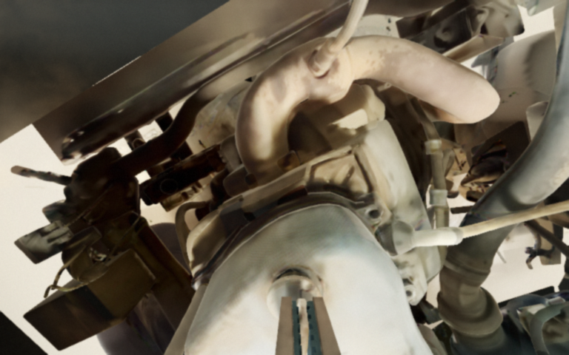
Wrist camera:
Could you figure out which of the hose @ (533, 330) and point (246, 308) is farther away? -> the hose @ (533, 330)
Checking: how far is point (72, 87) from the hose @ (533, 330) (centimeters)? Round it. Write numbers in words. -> sixty-six centimetres
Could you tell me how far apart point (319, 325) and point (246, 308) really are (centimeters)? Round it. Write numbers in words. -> six centimetres
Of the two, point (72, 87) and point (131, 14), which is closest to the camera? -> point (131, 14)
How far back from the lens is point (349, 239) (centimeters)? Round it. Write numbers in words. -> twelve centimetres
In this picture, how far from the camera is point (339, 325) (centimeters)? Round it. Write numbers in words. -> eleven centimetres
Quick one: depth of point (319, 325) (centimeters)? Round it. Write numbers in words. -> eight centimetres
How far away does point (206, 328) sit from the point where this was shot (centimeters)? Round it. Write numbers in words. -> twelve centimetres
